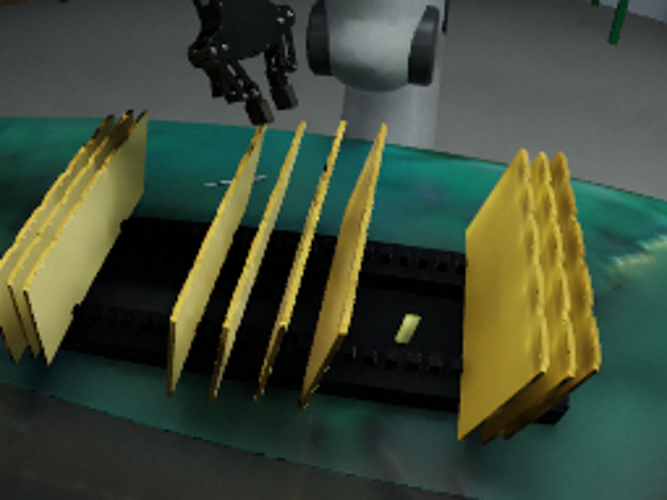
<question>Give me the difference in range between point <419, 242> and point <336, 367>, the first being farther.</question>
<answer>13 centimetres</answer>
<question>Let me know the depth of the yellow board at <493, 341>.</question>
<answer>37 centimetres</answer>
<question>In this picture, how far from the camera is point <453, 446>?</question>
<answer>39 centimetres</answer>
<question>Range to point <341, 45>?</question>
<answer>62 centimetres</answer>
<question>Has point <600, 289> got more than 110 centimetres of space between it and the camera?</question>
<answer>no</answer>
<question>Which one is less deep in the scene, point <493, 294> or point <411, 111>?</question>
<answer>point <493, 294></answer>
